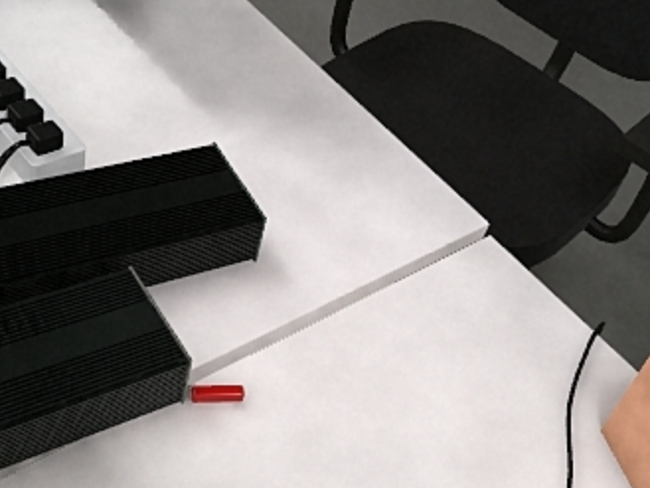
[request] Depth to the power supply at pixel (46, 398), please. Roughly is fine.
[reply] It's about 0.83 m away.
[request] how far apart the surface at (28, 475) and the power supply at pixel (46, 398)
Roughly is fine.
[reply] Roughly 0.07 m in a straight line.
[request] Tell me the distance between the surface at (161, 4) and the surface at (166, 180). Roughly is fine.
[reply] My estimate is 0.38 m.
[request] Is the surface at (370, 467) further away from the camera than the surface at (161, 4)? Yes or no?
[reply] no
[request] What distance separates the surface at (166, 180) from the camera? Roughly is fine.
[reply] 1.02 m or so.
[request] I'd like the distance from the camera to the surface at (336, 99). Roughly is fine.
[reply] Maybe 1.26 m.
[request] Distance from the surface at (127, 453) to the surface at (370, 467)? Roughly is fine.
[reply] It comes to 0.20 m.
